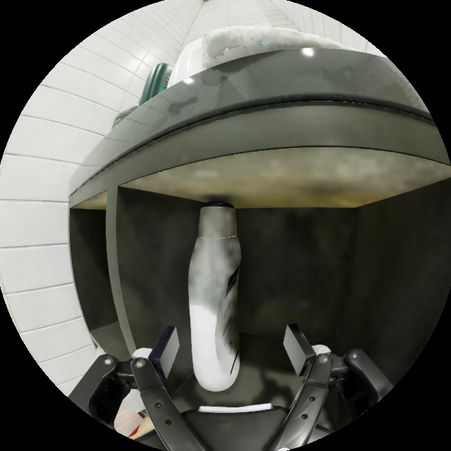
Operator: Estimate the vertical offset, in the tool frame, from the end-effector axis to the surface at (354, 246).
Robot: 5.0 cm up
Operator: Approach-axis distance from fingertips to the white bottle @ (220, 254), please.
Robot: approximately 1.6 cm
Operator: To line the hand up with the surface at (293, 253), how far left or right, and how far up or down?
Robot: 9.7 cm right, then 3.8 cm up
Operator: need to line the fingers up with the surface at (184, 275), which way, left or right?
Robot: left
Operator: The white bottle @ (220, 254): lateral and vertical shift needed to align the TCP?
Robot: 0.8 cm left, then 6.0 cm up
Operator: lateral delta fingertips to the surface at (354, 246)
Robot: 18.1 cm right
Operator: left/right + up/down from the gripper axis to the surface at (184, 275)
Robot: 4.5 cm left, then 3.2 cm up
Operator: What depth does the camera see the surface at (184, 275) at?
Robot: approximately 15.1 cm
